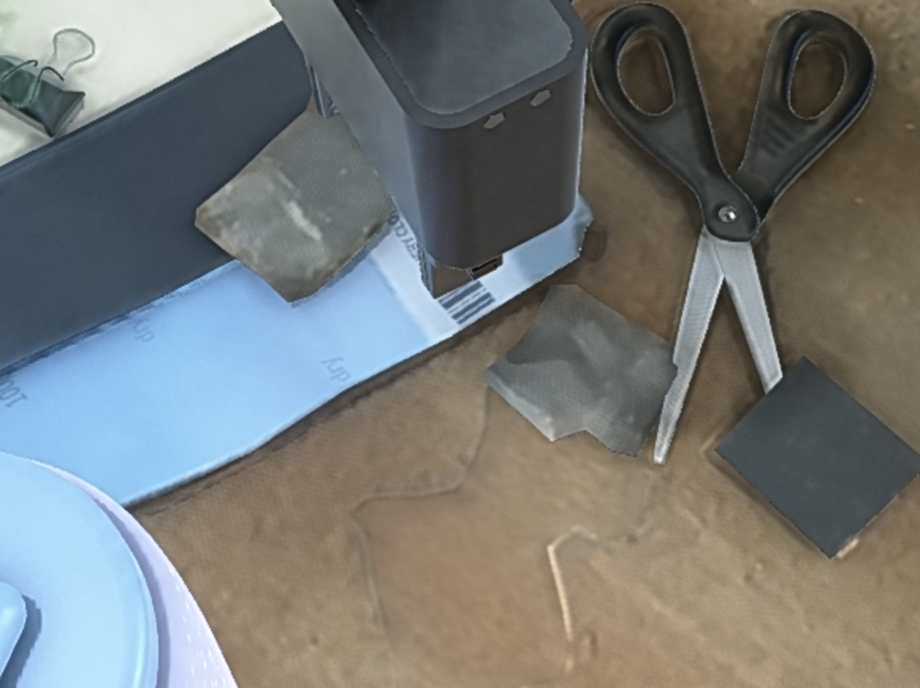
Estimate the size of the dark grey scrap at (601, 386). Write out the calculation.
Actual span ≈ 5.2 cm
Edge pixels: (521, 337), (658, 421)
Apparent span = √((658 - 521)² + (421 - 337)²) = 161 px
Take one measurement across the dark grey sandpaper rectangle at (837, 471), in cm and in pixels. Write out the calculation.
Actual span ≈ 4.9 cm
Edge pixels: (761, 400), (880, 512)
Apparent span = √((880 - 761)² + (512 - 400)²) = 163 px
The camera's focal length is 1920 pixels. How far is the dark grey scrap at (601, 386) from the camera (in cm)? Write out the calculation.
Depth = focal length × actual span / apparent span = 1920 × 5.2 / 161 = 62.0 cm
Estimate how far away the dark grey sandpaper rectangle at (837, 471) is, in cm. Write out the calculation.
Depth = focal length × actual span / apparent span = 1920 × 4.9 / 163 = 57.7 cm
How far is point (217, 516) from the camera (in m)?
0.608
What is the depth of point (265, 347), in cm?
62.9
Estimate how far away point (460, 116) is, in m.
0.420
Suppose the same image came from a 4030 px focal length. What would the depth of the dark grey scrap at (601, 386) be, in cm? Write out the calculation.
Depth = focal length × actual span / apparent span = 4030 × 5.2 / 161 = 130.2 cm
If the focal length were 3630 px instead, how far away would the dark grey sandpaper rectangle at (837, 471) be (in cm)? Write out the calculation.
Depth = focal length × actual span / apparent span = 3630 × 4.9 / 163 = 109.1 cm
